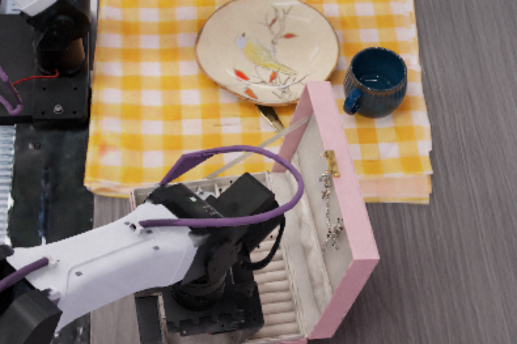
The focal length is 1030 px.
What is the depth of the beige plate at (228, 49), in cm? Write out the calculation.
Real span ~ 19.6 cm
Edge pixels: (208, 18), (329, 78)
Apparent span = sqrt((329 - 208)**2 + (78 - 18)**2) = 135 px
Distance = focal length * real span / apparent span = 1030 * 19.6 / 135 = 149.5 cm
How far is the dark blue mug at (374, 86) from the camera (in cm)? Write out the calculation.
Real span ~ 9.7 cm
Edge pixels: (374, 47), (374, 119)
Apparent span = 119 - 47 = 72 px
Distance = focal length * real span / apparent span = 1030 * 9.7 / 72 = 138.8 cm
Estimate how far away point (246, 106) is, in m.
1.41
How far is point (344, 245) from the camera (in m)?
1.09
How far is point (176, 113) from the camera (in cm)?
139.2
